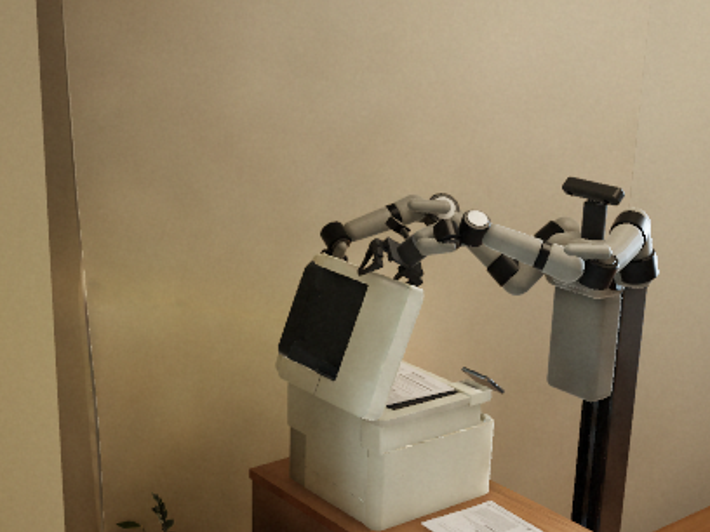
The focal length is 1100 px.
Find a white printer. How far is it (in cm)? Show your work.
Position in the image: (329, 332)
Opposite edges: (275, 367), (492, 439)
Span in the image = √((492 - 275)² + (439 - 367)²) = 229 px
True span ≈ 54.2 cm
Depth = focal length · true span / span in the image = 1100 · 54.2 / 229 = 260.3 cm
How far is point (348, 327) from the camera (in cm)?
249.5
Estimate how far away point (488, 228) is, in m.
2.37
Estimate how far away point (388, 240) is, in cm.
238.4
